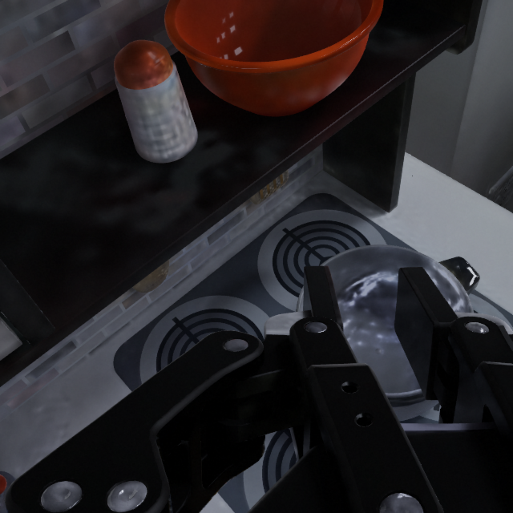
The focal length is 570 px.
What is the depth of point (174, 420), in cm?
9.7
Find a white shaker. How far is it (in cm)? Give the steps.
Pixel: (157, 86)
Edges: (133, 40), (173, 161)
Apparent size = sqrt((173 - 133)**2 + (161 - 40)**2) = 127 px
Physical size ~ 6.2 cm
Distance from the camera = focal length * physical size / apparent size = 570 * 6.2 / 127 = 27.8 cm
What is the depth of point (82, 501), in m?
0.08
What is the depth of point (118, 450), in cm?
8.9
